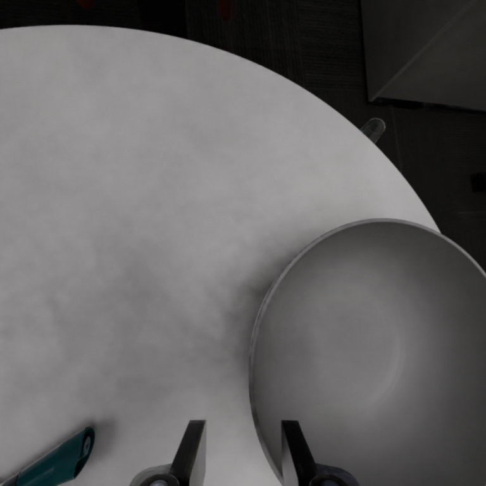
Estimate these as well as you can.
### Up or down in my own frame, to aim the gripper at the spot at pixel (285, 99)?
Up.

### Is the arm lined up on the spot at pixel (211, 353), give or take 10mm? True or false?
False.

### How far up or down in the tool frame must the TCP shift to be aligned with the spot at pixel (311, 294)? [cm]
Up: 5.9cm.

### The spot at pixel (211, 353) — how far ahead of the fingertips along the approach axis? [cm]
Around 7.9cm.

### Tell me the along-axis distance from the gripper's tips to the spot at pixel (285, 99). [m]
Around 0.087m.

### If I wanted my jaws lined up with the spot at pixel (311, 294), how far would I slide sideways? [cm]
Right: 5.3cm.

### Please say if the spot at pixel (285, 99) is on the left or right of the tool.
Right.

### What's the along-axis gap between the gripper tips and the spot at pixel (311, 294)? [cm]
Around 8.8cm.

